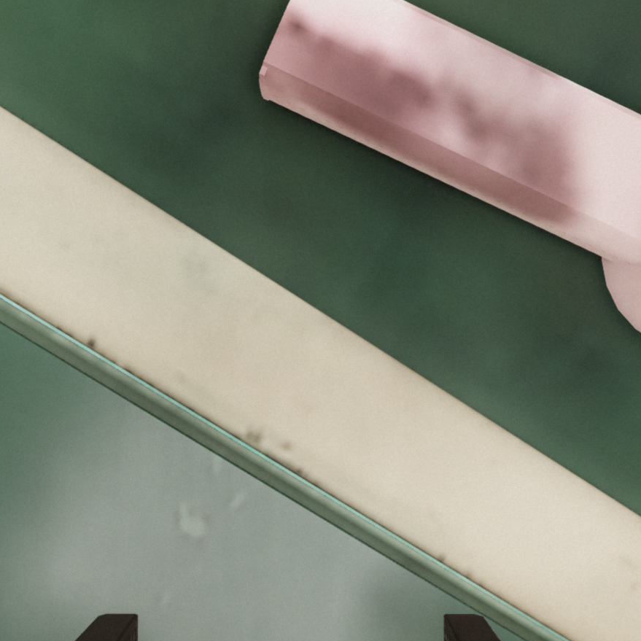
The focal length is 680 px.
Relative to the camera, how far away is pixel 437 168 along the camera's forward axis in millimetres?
181

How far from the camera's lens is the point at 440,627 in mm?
202

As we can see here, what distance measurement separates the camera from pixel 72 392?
0.629 ft

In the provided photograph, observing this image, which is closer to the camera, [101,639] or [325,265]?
[101,639]

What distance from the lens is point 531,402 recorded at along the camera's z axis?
20.5 cm

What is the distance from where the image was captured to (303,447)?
7.78 inches

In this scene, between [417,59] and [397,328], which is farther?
[397,328]

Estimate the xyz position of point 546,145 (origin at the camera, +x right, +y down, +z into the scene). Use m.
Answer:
(0.057, -0.044, 0.173)

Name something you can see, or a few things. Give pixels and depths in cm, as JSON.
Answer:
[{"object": "fan housing", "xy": [344, 58], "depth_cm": 17.1}]

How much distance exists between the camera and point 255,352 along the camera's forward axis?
19.6 cm

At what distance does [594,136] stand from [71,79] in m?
0.141

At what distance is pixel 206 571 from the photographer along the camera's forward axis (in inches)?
7.73

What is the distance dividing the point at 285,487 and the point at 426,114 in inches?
4.33

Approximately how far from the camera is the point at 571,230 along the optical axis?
7.14 inches

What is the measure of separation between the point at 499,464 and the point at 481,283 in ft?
0.176

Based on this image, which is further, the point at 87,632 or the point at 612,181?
the point at 612,181

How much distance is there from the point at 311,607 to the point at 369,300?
0.091m

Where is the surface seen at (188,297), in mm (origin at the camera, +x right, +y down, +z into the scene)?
(-37, -6, 194)
